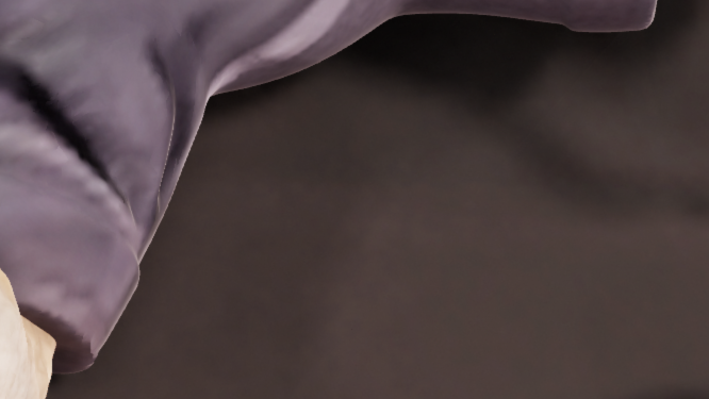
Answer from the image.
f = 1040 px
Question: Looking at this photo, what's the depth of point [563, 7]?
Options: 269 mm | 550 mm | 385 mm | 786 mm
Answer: 269 mm

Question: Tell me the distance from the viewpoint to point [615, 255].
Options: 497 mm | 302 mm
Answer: 302 mm

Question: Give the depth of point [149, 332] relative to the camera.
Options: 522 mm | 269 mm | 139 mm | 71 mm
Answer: 269 mm

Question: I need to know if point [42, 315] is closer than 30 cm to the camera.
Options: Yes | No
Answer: Yes

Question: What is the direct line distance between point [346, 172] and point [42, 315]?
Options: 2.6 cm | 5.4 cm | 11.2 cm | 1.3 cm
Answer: 11.2 cm

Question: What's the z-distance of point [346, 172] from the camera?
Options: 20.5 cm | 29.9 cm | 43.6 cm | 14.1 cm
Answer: 29.9 cm

